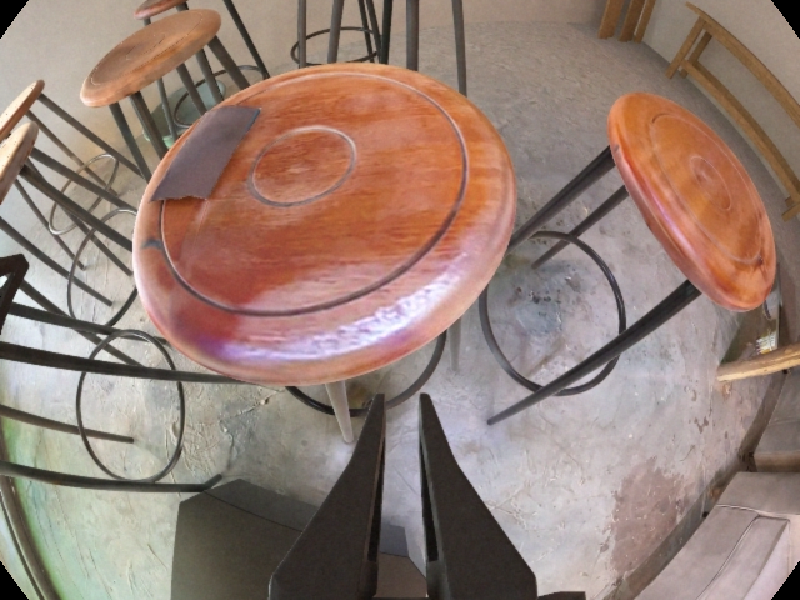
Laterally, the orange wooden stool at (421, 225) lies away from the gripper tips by 1.3 cm right.
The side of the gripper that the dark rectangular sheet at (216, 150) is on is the left.
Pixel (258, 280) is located 12.6 cm from the end effector's fingertips.
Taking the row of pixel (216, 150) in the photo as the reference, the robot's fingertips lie below it.
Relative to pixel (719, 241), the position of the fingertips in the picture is lower.
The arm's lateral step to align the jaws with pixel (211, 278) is 12.6 cm left.
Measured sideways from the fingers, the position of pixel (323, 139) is 6.4 cm left.
